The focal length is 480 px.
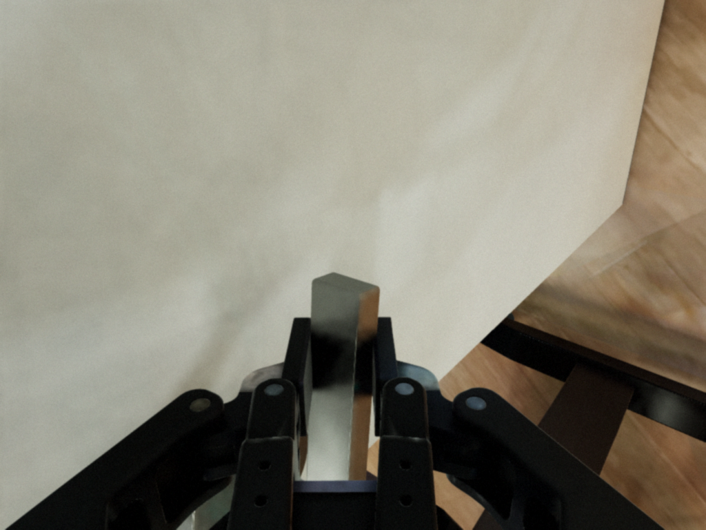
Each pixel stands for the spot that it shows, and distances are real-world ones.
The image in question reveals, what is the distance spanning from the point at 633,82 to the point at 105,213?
813mm

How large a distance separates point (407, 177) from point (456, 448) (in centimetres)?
17.8

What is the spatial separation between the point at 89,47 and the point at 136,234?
0.055 m

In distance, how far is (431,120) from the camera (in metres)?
0.284

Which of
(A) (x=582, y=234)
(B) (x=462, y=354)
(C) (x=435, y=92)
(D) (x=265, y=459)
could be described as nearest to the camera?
(D) (x=265, y=459)

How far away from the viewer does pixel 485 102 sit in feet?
1.100

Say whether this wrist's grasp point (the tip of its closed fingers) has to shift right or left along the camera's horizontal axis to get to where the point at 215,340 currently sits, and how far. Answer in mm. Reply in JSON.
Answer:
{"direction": "left", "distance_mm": 51}

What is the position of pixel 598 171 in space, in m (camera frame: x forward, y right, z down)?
(0.674, 0.344, -0.131)

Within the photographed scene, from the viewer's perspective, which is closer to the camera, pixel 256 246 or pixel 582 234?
pixel 256 246

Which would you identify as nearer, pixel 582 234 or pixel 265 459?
pixel 265 459

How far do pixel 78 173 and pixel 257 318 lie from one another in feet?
0.304

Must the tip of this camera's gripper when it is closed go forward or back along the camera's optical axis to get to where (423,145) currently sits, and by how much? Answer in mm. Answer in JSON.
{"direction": "forward", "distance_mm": 105}

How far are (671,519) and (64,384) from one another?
130.7 centimetres

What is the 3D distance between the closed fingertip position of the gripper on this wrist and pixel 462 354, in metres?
0.257

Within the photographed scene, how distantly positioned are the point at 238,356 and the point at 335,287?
0.242 feet

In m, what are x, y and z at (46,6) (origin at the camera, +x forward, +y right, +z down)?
(0.122, -0.078, -0.065)

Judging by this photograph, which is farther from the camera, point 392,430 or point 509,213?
point 509,213

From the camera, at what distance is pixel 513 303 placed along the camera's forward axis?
496mm

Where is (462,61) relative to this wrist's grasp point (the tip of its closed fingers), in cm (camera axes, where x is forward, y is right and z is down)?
(11.9, 7.1, -15.3)

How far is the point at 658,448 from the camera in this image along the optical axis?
3.363 ft

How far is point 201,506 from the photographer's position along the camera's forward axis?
7.44 inches

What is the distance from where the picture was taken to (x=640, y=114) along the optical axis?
84.6 centimetres

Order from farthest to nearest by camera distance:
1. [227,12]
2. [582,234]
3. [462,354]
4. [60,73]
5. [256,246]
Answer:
1. [582,234]
2. [462,354]
3. [256,246]
4. [227,12]
5. [60,73]

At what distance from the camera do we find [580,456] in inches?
27.21

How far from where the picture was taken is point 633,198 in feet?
3.015

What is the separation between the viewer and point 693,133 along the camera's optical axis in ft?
2.735

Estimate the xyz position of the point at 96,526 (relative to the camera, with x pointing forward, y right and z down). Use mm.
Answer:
(94, -50, 51)
